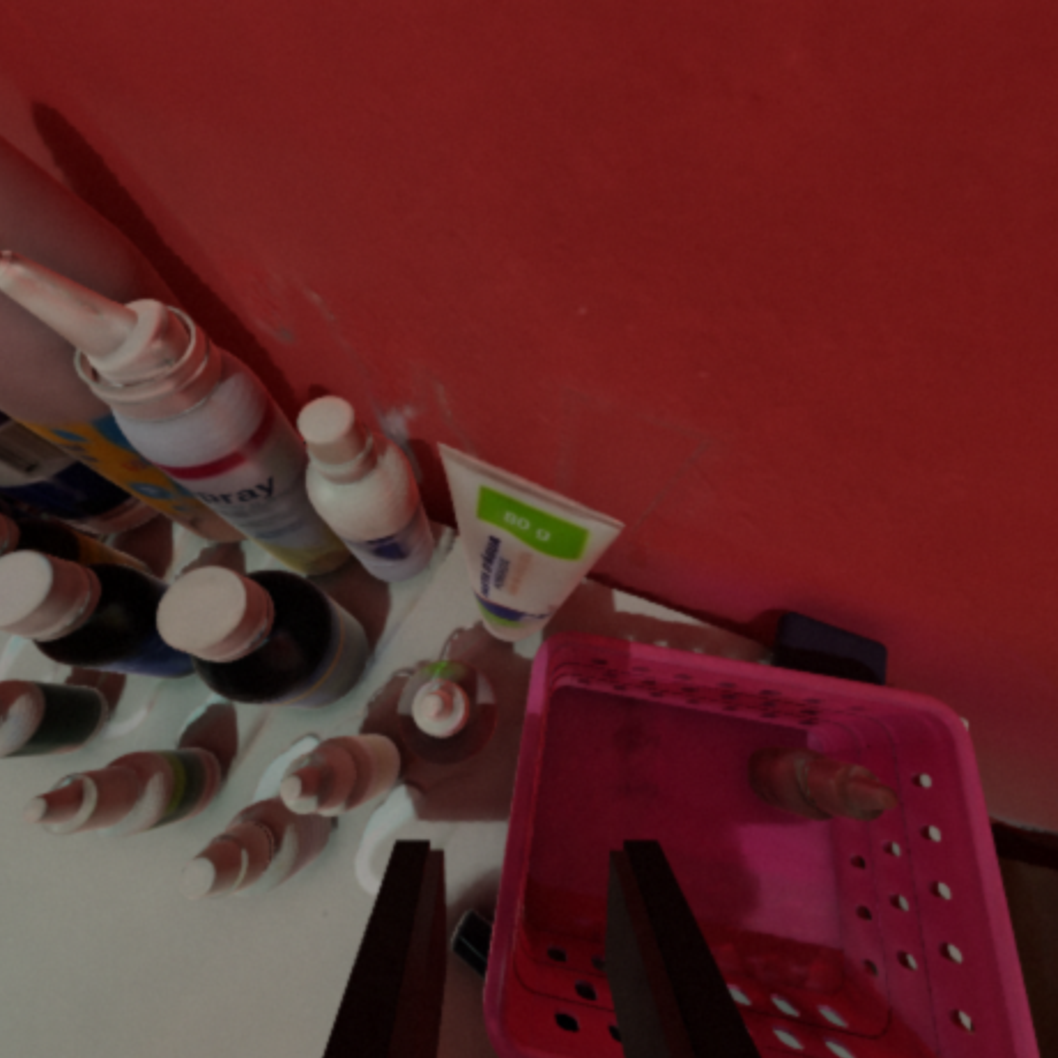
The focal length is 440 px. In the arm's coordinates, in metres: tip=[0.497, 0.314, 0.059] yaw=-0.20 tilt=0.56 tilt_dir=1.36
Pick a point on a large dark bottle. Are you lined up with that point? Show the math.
Large dark bottle: at (290, 670)
Going straight down, the gripper lands at: (516, 837)
Offset right in the image ~ -0.080 m
Offset up in the image ~ 0.052 m
Image right, in the arm's axes = (cos(yaw), sin(yaw)) = (cos(-0.20), sin(-0.20)) = (0.980, -0.199)
Image up, in the arm's axes = (-sin(yaw), cos(yaw)) = (0.199, 0.980)
Move = offset right * image right + offset up * image up = -0.080 * (0.980, -0.199) + 0.052 * (0.199, 0.980) = (-0.068, 0.067) m
New position = tip + move = (0.497, 0.314) + (-0.068, 0.067) = (0.429, 0.381) m
Length of the move = sqrt((-0.068)**2 + 0.067**2) = 0.095 m
Lined up (within 0.02 m)? 0.095 >= 0.02, so no
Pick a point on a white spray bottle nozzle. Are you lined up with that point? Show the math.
White spray bottle nozzle: at (106, 334)
Going straight down, the gripper lands at: (516, 837)
Offset right in the image ~ -0.107 m
Offset up in the image ~ 0.127 m
Image right, in the arm's axes = (cos(yaw), sin(yaw)) = (cos(-0.20), sin(-0.20)) = (0.980, -0.199)
Image up, in the arm's axes = (-sin(yaw), cos(yaw)) = (0.199, 0.980)
Move = offset right * image right + offset up * image up = -0.107 * (0.980, -0.199) + 0.127 * (0.199, 0.980) = (-0.080, 0.146) m
New position = tip + move = (0.497, 0.314) + (-0.080, 0.146) = (0.417, 0.460) m
Length of the move = sqrt((-0.080)**2 + 0.146**2) = 0.166 m
Lined up (within 0.02 m)? 0.166 >= 0.02, so no
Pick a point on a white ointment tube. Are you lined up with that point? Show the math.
White ointment tube: at (530, 583)
Going straight down, the gripper lands at: (516, 837)
Offset right in the image ~ 0.005 m
Offset up in the image ~ 0.077 m
Image right, in the arm's axes = (cos(yaw), sin(yaw)) = (cos(-0.20), sin(-0.20)) = (0.980, -0.199)
Image up, in the arm's axes = (-sin(yaw), cos(yaw)) = (0.199, 0.980)
Move = offset right * image right + offset up * image up = 0.005 * (0.980, -0.199) + 0.077 * (0.199, 0.980) = (0.020, 0.074) m
New position = tip + move = (0.497, 0.314) + (0.020, 0.074) = (0.517, 0.388) m
Length of the move = sqrt(0.020**2 + 0.074**2) = 0.077 m
Lined up (within 0.02 m)? 0.077 >= 0.02, so no
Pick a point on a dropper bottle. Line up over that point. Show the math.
Dropper bottle: at (366, 755)
Going straight down, the gripper lands at: (516, 837)
Offset right in the image ~ -0.054 m
Offset up in the image ~ 0.024 m
Image right, in the arm's axes = (cos(yaw), sin(yaw)) = (cos(-0.20), sin(-0.20)) = (0.980, -0.199)
Image up, in the arm's axes = (-sin(yaw), cos(yaw)) = (0.199, 0.980)
Move = offset right * image right + offset up * image up = -0.054 * (0.980, -0.199) + 0.024 * (0.199, 0.980) = (-0.048, 0.034) m
New position = tip + move = (0.497, 0.314) + (-0.048, 0.034) = (0.449, 0.348) m
Length of the move = sqrt((-0.048)**2 + 0.034**2) = 0.059 m
Lined up to begin with (within 0.02 m)? 0.059 >= 0.02, so no
